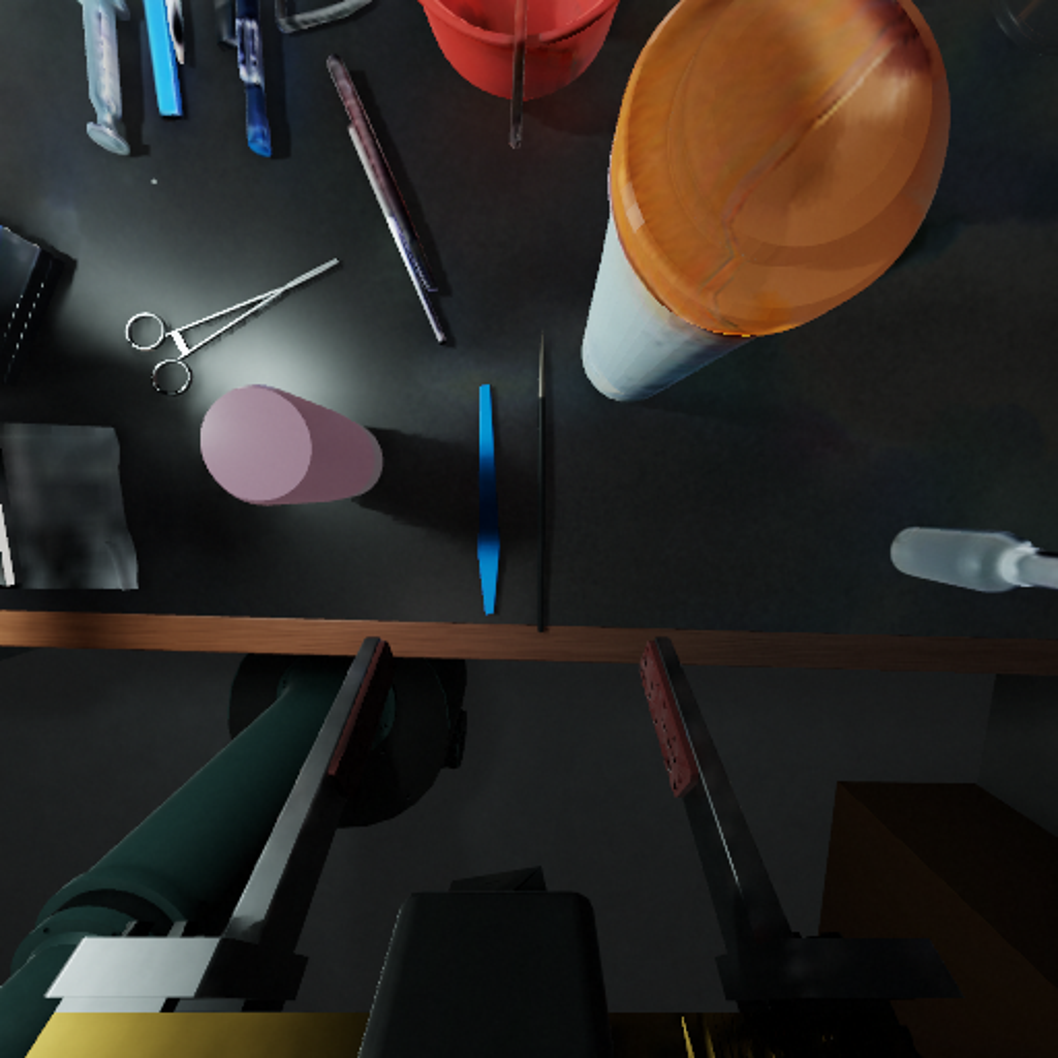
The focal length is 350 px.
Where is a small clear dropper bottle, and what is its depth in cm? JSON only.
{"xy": [972, 556], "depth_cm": 17.7}
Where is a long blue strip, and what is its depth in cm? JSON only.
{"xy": [492, 542], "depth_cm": 21.6}
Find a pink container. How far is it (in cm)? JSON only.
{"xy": [282, 426], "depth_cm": 14.0}
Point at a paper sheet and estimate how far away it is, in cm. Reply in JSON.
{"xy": [77, 505], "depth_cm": 21.4}
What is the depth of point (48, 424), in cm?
20.9
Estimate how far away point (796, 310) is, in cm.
8.4
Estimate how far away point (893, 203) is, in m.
0.081
